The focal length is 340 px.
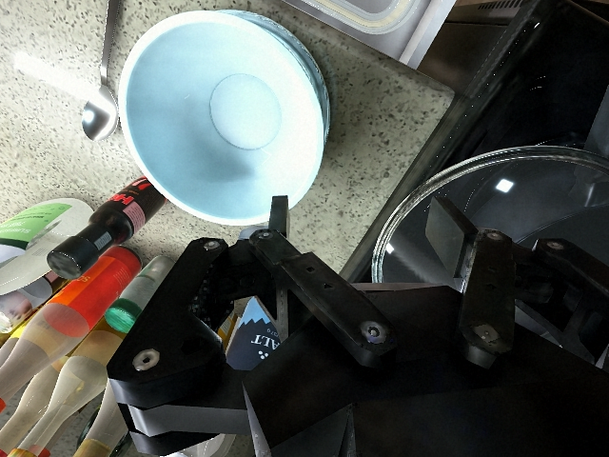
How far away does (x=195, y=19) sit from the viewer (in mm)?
259

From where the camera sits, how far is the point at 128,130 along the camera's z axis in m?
0.315

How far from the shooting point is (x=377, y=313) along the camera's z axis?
0.082 meters

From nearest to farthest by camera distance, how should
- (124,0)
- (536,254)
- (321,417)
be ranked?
(321,417) < (536,254) < (124,0)

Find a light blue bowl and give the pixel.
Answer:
[234,80]

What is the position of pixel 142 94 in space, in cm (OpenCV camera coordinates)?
(-14.8, -12.2, 31.4)

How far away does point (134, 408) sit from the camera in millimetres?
74

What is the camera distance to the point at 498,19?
0.330 meters

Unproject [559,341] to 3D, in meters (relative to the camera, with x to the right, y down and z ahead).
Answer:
(0.084, 0.037, 0.114)

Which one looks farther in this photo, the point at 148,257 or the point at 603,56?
the point at 148,257

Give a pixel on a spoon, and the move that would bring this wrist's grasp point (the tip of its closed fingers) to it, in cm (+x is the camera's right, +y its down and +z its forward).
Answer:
(99, 103), offset (-26.1, -13.3, 22.1)

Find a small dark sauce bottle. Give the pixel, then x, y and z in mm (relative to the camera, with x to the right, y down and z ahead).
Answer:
(124, 210), at (-193, -19, 369)

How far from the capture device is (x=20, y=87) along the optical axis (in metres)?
0.401

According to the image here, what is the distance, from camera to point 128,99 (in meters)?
0.303

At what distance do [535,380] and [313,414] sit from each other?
0.049 meters

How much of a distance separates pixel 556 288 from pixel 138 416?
0.457ft

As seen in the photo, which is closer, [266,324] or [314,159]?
[314,159]

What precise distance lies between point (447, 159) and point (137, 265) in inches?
17.07

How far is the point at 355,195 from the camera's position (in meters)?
0.409

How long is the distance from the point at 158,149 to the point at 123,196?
0.079m
